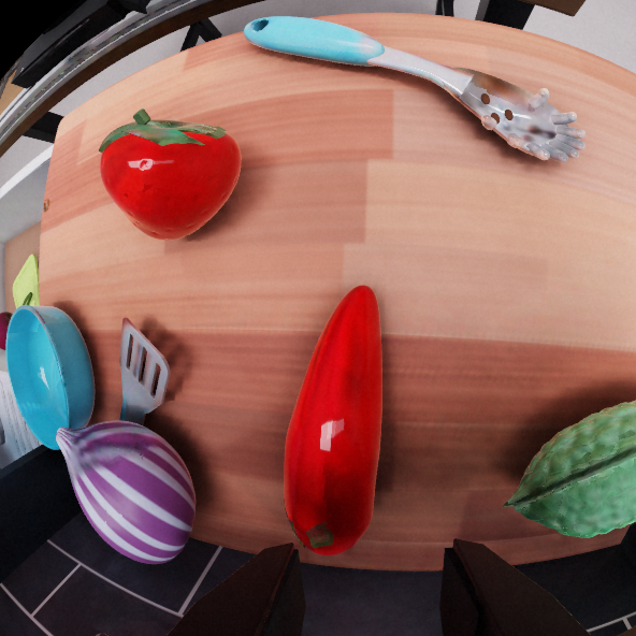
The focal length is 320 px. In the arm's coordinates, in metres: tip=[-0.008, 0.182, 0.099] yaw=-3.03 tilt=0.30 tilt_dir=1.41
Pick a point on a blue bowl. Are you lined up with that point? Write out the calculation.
Blue bowl: at (39, 352)
Where the gripper would land: (379, 481)
Gap right in the image ≈ -0.194 m
Gap up in the image ≈ 0.049 m
Image right, in the arm's axes = (cos(yaw), sin(yaw)) = (cos(-3.03), sin(-3.03)) = (-0.994, -0.111)
Image up, in the arm's axes = (-sin(yaw), cos(yaw)) = (0.111, -0.994)
Move = gap right × image right + gap up × image up = -0.194 × (-0.994, -0.111) + 0.049 × (0.111, -0.994) = (0.198, -0.027) m
New position = tip + move = (-0.008, 0.182) + (0.198, -0.027) = (0.190, 0.155) m
Length of the move = √(0.198² + (-0.027)²) = 0.200 m
Lined up (within 0.02 m)? 0.200 ≥ 0.02, so no
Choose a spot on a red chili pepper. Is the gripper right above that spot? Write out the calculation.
Red chili pepper: at (341, 435)
Where the gripper would land: (379, 481)
Gap right in the image ≈ -0.009 m
Gap up in the image ≈ 0.033 m
Image right, in the arm's axes = (cos(yaw), sin(yaw)) = (cos(-3.03), sin(-3.03)) = (-0.994, -0.111)
Image up, in the arm's axes = (-sin(yaw), cos(yaw)) = (0.111, -0.994)
Move = gap right × image right + gap up × image up = -0.009 × (-0.994, -0.111) + 0.033 × (0.111, -0.994) = (0.013, -0.032) m
New position = tip + move = (-0.008, 0.182) + (0.013, -0.032) = (0.005, 0.150) m
Length of the move = √(0.013² + (-0.032)²) = 0.035 m
Lined up (within 0.02 m)? 0.035 ≥ 0.02, so no
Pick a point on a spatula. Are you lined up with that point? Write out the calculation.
Spatula: at (144, 403)
Where the gripper would land: (379, 481)
Gap right in the image ≈ -0.098 m
Gap up in the image ≈ 0.028 m
Image right, in the arm's axes = (cos(yaw), sin(yaw)) = (cos(-3.03), sin(-3.03)) = (-0.994, -0.111)
Image up, in the arm's axes = (-sin(yaw), cos(yaw)) = (0.111, -0.994)
Move = gap right × image right + gap up × image up = -0.098 × (-0.994, -0.111) + 0.028 × (0.111, -0.994) = (0.101, -0.017) m
New position = tip + move = (-0.008, 0.182) + (0.101, -0.017) = (0.093, 0.165) m
Length of the move = √(0.101² + (-0.017)²) = 0.102 m
Lined up (within 0.02 m)? 0.102 ≥ 0.02, so no
